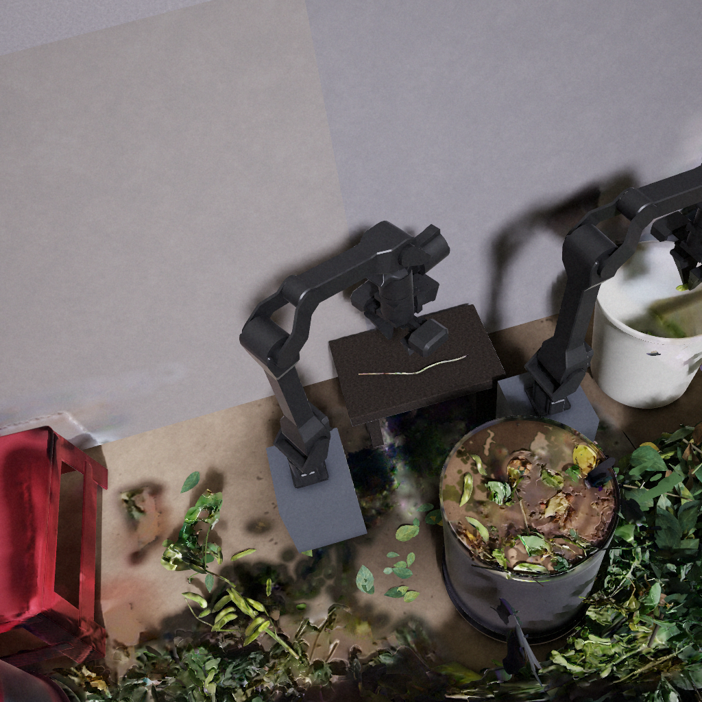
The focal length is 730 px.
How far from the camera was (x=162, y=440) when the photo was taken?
1.643m

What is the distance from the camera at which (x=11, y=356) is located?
4.519ft

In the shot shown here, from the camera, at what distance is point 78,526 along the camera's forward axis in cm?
154.1

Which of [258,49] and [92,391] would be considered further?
[92,391]

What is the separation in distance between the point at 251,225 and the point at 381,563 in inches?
26.94

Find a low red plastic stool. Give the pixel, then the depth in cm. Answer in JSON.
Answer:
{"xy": [49, 456], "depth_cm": 137.8}

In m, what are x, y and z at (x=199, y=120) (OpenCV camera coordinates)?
(-0.230, -0.348, 1.100)

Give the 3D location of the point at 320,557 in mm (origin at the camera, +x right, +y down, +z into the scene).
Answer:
(-60, 406, 1428)

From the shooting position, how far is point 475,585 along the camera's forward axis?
3.799 ft

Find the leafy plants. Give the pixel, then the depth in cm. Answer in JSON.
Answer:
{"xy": [667, 589], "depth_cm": 111.0}

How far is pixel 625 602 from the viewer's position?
108.4 centimetres

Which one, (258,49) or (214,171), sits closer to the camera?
(258,49)

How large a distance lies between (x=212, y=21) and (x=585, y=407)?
898mm

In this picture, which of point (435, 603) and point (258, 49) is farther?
point (435, 603)

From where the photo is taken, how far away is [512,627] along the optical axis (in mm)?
1233

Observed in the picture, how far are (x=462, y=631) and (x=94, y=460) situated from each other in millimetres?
840

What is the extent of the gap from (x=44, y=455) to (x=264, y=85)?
800 millimetres

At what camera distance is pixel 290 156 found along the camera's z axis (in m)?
1.189

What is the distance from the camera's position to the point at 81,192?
1.145 meters
